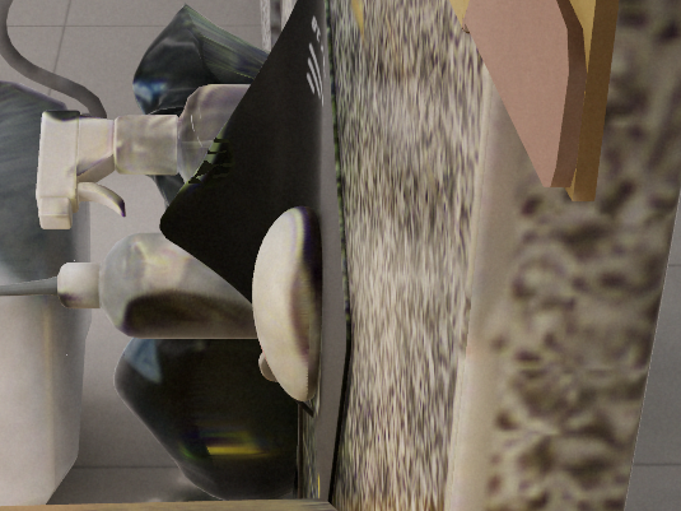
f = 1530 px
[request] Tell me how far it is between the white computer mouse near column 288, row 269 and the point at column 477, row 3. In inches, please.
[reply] 16.9 in
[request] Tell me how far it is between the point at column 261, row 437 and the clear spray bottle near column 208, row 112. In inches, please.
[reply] 9.2 in
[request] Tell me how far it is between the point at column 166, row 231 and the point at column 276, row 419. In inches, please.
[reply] 7.1 in
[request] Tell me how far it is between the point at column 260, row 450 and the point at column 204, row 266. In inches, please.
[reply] 6.1 in
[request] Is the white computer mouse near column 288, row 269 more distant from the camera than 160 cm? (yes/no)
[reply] No
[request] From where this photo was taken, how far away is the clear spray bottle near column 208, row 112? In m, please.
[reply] 0.761 m
